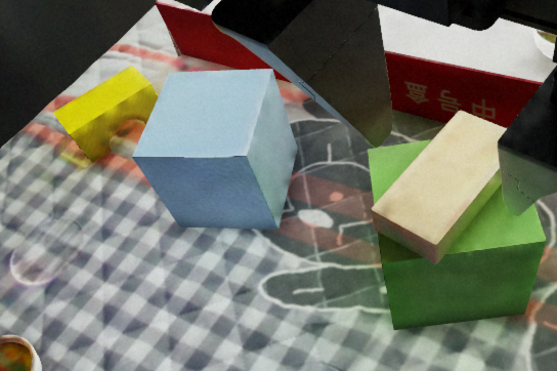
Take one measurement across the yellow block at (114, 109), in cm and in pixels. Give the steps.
Real size ≈ 5.9 cm
Edge pixels: (72, 138), (152, 85)
Apparent size = √((152 - 72)² + (138 - 85)²) = 96 px
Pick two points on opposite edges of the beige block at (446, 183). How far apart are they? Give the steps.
Real size ≈ 3.2 cm
Edge pixels: (414, 158), (479, 209)
Apparent size = √((479 - 414)² + (209 - 158)²) = 83 px
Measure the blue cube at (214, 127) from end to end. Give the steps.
Real size ≈ 8.3 cm
Edge pixels: (214, 70), (214, 228)
Apparent size = 228 - 70 = 158 px
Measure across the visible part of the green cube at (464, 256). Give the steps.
Real size ≈ 6.0 cm
Edge pixels: (383, 270), (545, 243)
Apparent size = √((545 - 383)² + (270 - 243)²) = 164 px
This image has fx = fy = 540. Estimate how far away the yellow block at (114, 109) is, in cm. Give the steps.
Depth = focal length · real size / apparent size = 540 · 5.9 / 96 = 33.2 cm
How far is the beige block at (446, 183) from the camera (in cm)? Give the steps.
Depth = focal length · real size / apparent size = 540 · 3.2 / 83 = 20.8 cm
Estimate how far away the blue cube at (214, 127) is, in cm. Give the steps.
Depth = focal length · real size / apparent size = 540 · 8.3 / 158 = 28.4 cm
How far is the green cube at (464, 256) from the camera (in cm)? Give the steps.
Depth = focal length · real size / apparent size = 540 · 6.0 / 164 = 19.8 cm
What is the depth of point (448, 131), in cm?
21.6
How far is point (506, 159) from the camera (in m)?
0.127
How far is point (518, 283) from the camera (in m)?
0.222
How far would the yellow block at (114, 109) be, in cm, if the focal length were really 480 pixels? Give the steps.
Depth = focal length · real size / apparent size = 480 · 5.9 / 96 = 29.5 cm
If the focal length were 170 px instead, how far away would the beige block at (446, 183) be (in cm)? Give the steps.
Depth = focal length · real size / apparent size = 170 · 3.2 / 83 = 6.6 cm
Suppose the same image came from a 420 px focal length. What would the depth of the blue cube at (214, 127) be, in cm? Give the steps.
Depth = focal length · real size / apparent size = 420 · 8.3 / 158 = 22.1 cm
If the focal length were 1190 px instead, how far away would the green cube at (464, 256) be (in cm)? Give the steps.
Depth = focal length · real size / apparent size = 1190 · 6.0 / 164 = 43.5 cm
